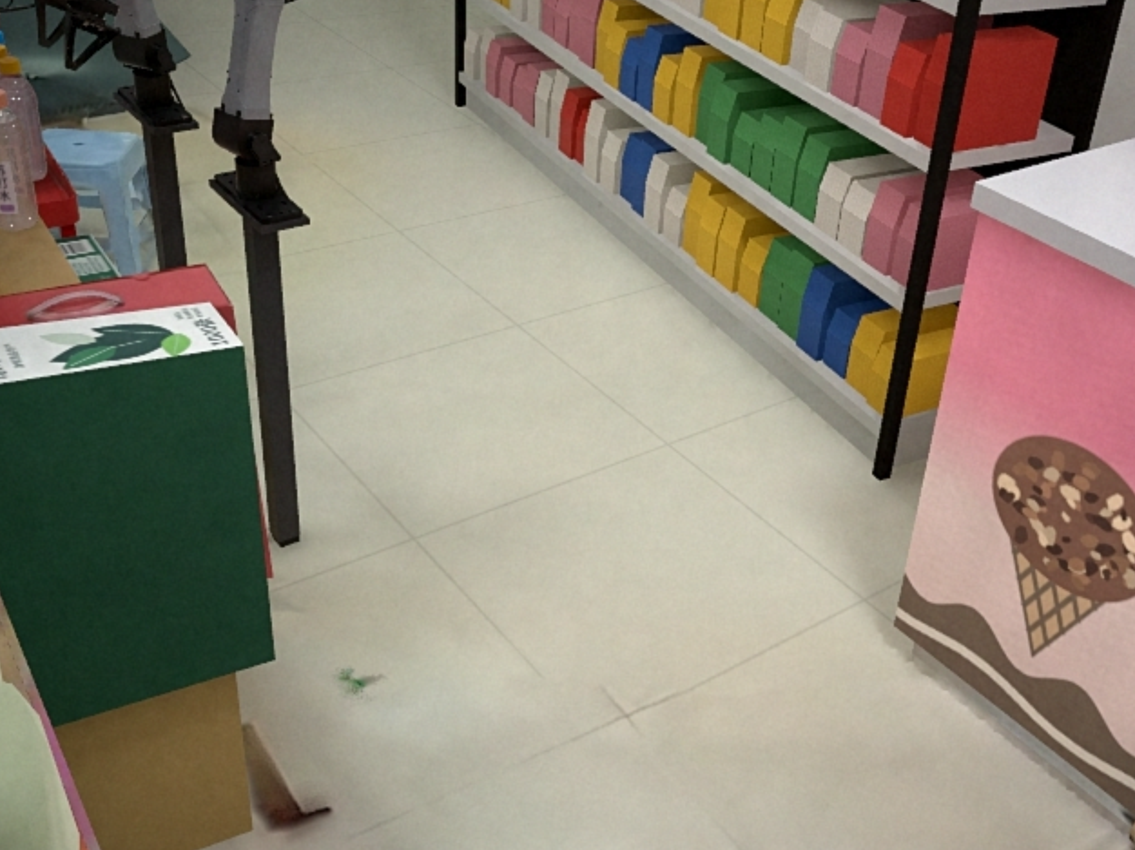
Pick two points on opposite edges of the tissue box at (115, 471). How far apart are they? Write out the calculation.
True size: about 48.2 cm
Edges: (88, 317), (155, 695)
Size in the image = sqrt((155 - 88)^2 + (695 - 317)^2) = 384 px
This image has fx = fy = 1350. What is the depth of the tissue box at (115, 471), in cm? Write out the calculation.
Depth = focal length * true size / size in the image = 1350 * 48.2 / 384 = 169.5 cm
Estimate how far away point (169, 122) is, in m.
2.405
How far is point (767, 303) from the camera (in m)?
3.215
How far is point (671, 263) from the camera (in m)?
3.562
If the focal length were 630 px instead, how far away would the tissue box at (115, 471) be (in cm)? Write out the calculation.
Depth = focal length * true size / size in the image = 630 * 48.2 / 384 = 79.1 cm
